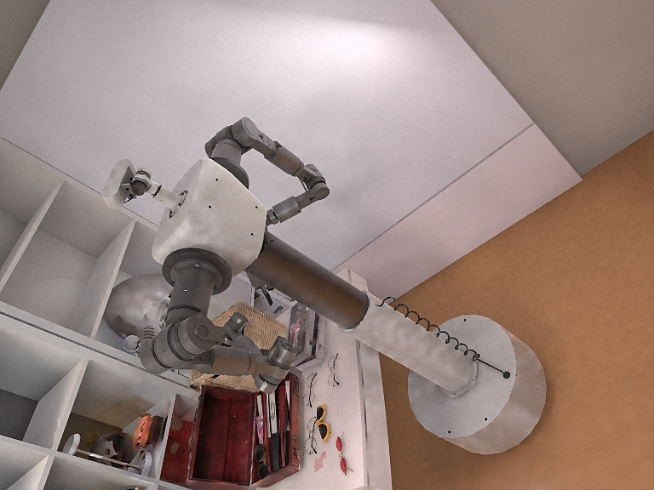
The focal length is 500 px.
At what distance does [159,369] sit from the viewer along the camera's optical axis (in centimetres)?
114.7

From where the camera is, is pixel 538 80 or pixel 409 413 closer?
pixel 538 80

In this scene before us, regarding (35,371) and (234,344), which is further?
(35,371)

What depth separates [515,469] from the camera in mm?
1933

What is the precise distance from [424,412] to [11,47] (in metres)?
2.136

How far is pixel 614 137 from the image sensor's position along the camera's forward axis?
2.251m

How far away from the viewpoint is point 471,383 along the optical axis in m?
1.919

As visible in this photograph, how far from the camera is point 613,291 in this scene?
199.7 centimetres

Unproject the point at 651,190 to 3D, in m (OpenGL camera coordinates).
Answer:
(1.356, 0.226, -2.089)

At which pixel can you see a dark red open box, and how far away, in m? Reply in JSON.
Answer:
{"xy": [218, 463], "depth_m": 1.891}

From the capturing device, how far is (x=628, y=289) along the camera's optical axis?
6.415 ft

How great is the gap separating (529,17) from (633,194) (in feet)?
2.908

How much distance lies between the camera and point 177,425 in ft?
6.689

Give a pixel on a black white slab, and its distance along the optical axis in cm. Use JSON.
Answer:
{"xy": [274, 419], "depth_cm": 190.9}

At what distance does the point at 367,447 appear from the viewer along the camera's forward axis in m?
1.595

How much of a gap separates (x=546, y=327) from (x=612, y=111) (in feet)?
3.211

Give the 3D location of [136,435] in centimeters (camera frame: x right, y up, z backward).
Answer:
(-69.9, -69.9, -183.9)

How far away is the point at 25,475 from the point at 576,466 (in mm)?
1856

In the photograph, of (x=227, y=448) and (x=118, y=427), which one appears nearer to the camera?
(x=227, y=448)
